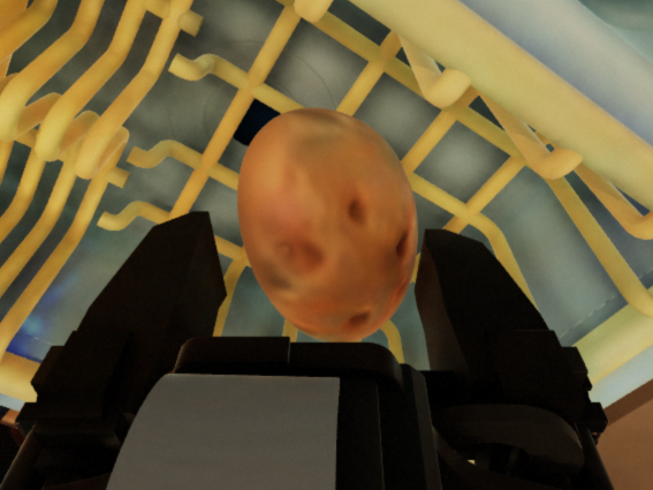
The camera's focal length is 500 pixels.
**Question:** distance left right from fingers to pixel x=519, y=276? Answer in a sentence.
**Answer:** The left/right displacement of pixel x=519, y=276 relative to the tool tip is 0.055 m to the right.

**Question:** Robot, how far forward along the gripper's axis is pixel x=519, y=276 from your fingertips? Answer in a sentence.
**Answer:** The fingertips would draw even with pixel x=519, y=276 after a forward move of 0.006 m.

